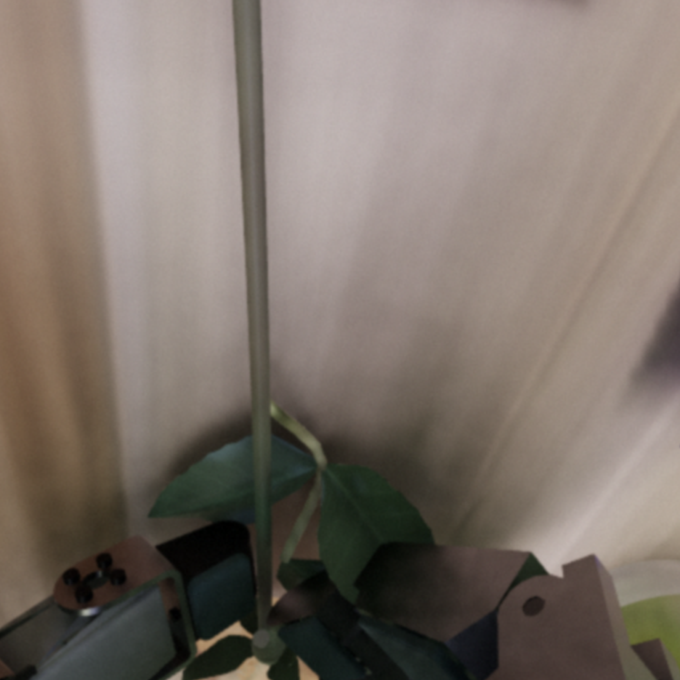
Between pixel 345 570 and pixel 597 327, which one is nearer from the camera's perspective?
pixel 345 570

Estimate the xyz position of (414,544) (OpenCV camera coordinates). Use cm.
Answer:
(1.8, 5.0, 11.7)

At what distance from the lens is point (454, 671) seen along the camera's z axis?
8.4 centimetres

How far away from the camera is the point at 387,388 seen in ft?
0.514

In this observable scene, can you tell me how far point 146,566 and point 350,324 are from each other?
8.3cm

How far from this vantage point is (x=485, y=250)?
5.43 inches

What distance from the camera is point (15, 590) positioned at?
0.667 feet

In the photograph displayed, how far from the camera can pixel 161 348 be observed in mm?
149

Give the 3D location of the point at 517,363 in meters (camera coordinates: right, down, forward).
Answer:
(0.051, 0.009, 0.153)

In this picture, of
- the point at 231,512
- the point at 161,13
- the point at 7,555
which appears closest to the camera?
the point at 161,13

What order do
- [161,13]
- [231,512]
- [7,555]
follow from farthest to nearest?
[7,555] → [231,512] → [161,13]

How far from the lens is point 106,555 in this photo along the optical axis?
11.9 centimetres

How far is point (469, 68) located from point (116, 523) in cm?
17.9

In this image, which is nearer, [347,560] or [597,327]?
[347,560]

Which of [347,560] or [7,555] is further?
[7,555]

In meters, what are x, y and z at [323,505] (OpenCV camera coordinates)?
(-0.005, 0.046, 0.133)

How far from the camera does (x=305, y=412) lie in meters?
0.161

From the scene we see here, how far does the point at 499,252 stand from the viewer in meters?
0.138

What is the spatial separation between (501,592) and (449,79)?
0.104 m

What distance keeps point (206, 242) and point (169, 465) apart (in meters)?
0.079

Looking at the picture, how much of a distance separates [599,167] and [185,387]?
12.1cm

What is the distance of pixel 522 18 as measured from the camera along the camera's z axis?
4.60 inches

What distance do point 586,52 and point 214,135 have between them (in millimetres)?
79
